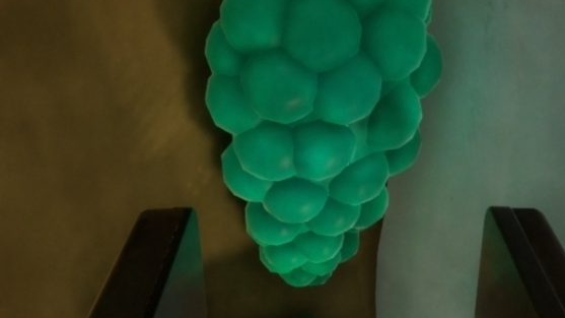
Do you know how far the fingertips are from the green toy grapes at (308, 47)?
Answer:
The straight-line distance between the gripper tips and the green toy grapes at (308, 47) is 1.2 in.
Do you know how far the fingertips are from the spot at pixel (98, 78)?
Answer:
The straight-line distance between the gripper tips and the spot at pixel (98, 78) is 2.0 in.
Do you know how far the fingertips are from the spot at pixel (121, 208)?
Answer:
The straight-line distance between the gripper tips and the spot at pixel (121, 208) is 1.9 in.
